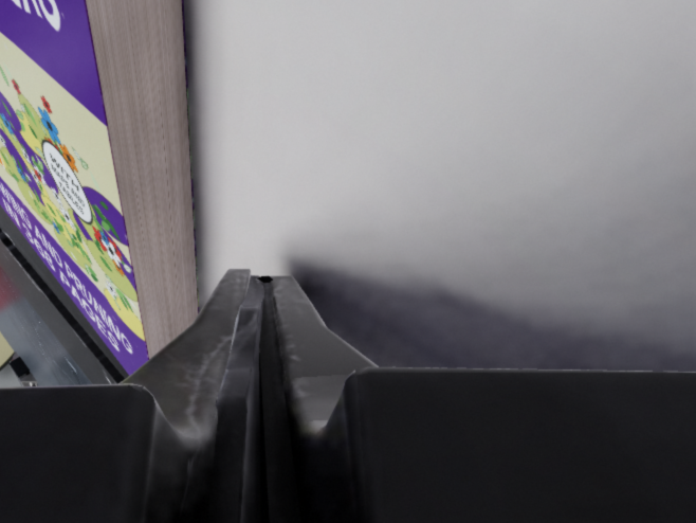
<question>Whether pixel column 99, row 330 is to the gripper's right. Answer yes or no.</question>
<answer>No</answer>
<question>Whether pixel column 147, row 179 is to the gripper's right. Answer yes or no.</question>
<answer>No</answer>
<question>Determine if the end effector, advanced 2 centimetres along its pointing direction, would still be short of pixel column 99, row 330. Answer yes or no.</question>
<answer>Yes</answer>
<question>How far is pixel column 147, row 179 in front of your fingers, counting only the direction they point? No need to be exact. Don't use digits.</question>
<answer>Two centimetres</answer>
